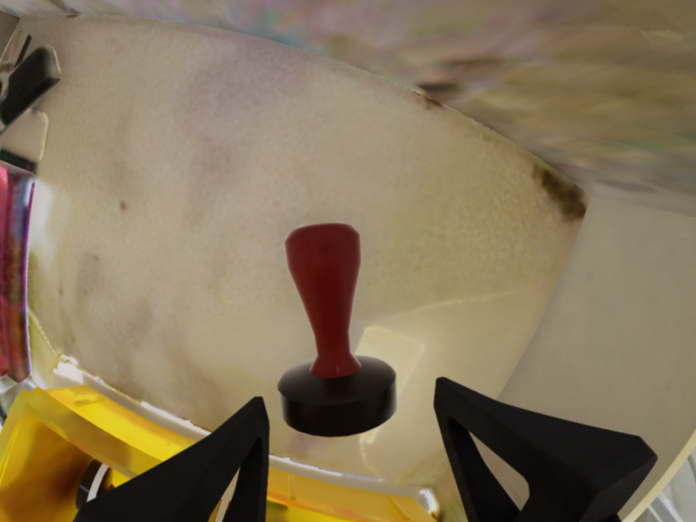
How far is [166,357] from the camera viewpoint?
137mm

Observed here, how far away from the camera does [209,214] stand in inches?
4.89

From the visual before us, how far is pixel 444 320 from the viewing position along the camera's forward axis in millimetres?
136

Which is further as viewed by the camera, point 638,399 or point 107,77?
point 107,77

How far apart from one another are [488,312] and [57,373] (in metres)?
0.249

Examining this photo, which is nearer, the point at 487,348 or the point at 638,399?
the point at 638,399

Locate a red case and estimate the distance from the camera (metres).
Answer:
(20, 189), 0.104 metres

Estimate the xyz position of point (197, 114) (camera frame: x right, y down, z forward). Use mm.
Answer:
(-61, -60, 115)

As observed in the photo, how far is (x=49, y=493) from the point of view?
97 millimetres

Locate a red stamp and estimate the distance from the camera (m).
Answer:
(344, 380), 0.105 m

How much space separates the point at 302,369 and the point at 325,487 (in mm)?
84

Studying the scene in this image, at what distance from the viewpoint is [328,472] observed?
0.154 meters

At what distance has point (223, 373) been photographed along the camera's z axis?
139mm

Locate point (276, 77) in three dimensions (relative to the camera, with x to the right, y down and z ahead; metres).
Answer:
(-0.027, -0.072, 0.113)

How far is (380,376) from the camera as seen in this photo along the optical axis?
0.353ft

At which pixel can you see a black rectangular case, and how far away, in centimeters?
(23, 80), 9.0 centimeters

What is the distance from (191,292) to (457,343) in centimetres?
11.9

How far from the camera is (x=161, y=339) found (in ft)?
0.444

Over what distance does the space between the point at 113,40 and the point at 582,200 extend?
236mm

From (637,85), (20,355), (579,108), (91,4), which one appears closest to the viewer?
(637,85)
